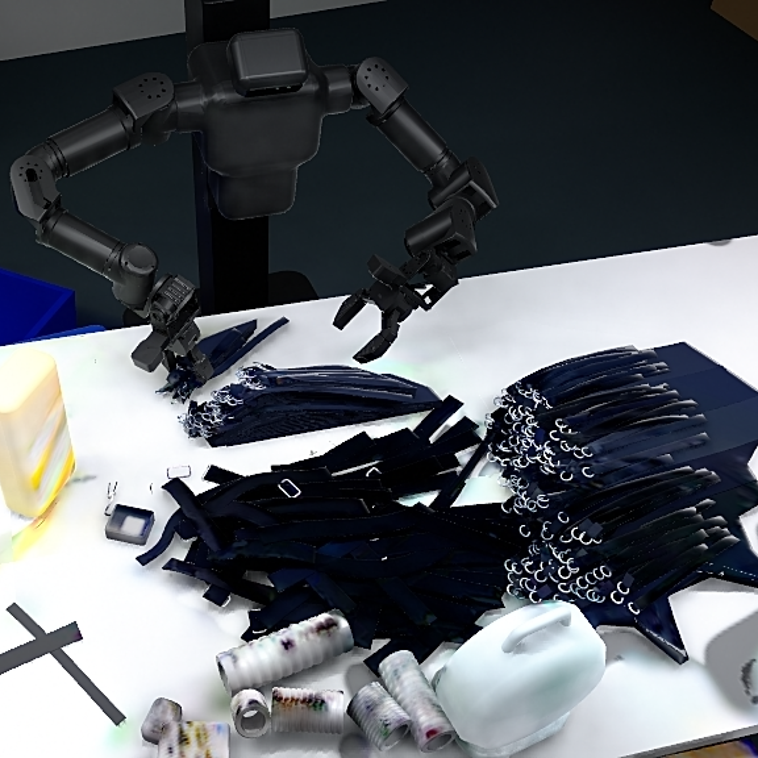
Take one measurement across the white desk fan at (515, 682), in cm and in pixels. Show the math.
Actual size ≈ 24.8 cm
Edge pixels: (452, 725), (594, 630)
Size in the image = √((594 − 452)² + (725 − 630)²) = 171 px
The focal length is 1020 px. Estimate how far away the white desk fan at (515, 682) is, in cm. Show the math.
Depth = focal length × actual size / size in the image = 1020 × 24.8 / 171 = 147.9 cm
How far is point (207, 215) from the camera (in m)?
2.54
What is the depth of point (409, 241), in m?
2.01
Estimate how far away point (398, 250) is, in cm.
368.2
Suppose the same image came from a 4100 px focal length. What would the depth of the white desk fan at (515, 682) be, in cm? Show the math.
Depth = focal length × actual size / size in the image = 4100 × 24.8 / 171 = 594.6 cm
